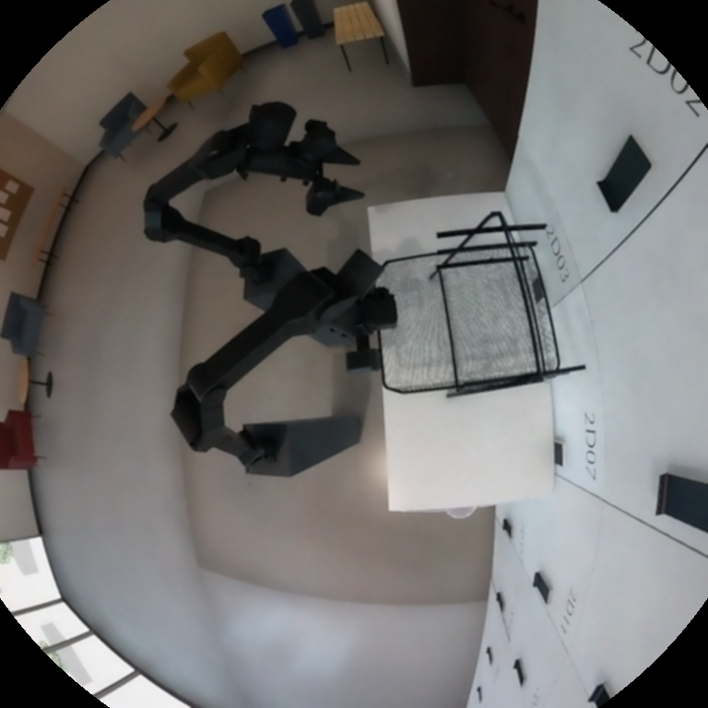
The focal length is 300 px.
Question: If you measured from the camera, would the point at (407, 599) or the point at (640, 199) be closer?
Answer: The point at (640, 199)

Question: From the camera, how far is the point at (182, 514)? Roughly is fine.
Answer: About 5 ft

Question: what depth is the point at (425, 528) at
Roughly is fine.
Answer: About 4 ft

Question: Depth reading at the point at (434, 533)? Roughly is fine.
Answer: About 4 ft

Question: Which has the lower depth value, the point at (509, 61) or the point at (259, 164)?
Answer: The point at (259, 164)

